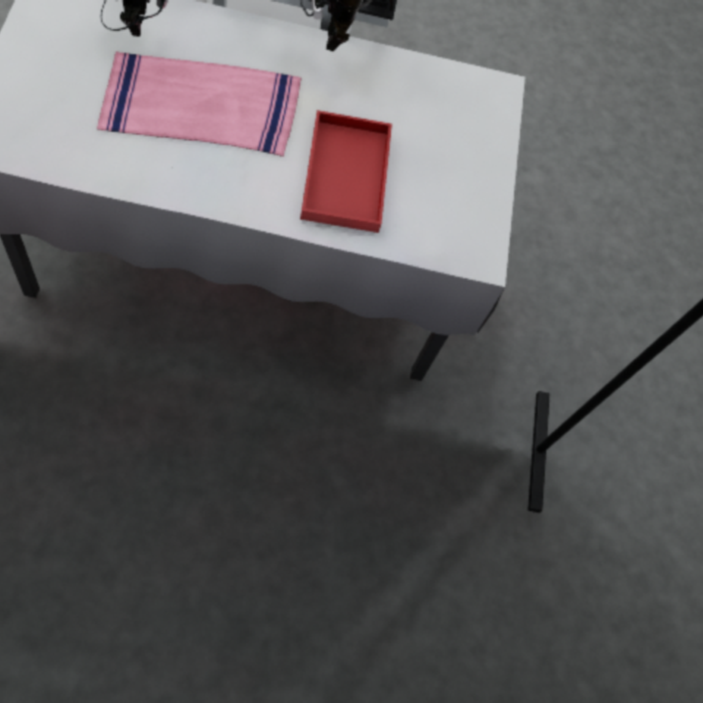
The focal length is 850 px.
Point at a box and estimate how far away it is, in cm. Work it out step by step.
Position in the image: (331, 191)
Endpoints: (309, 165), (386, 177)
Size in pixels = √((386 - 309)² + (177 - 165)²) = 78 px
True size ≈ 19.6 cm
Depth = focal length × true size / size in pixels = 850 × 19.6 / 78 = 213.6 cm
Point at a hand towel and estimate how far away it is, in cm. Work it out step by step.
Position in the image: (160, 113)
Endpoints: (107, 89), (294, 116)
Size in pixels = √((294 - 107)² + (116 - 89)²) = 189 px
True size ≈ 47.7 cm
Depth = focal length × true size / size in pixels = 850 × 47.7 / 189 = 214.5 cm
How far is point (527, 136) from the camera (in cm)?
324.6
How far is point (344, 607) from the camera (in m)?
2.431
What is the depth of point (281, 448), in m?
2.602
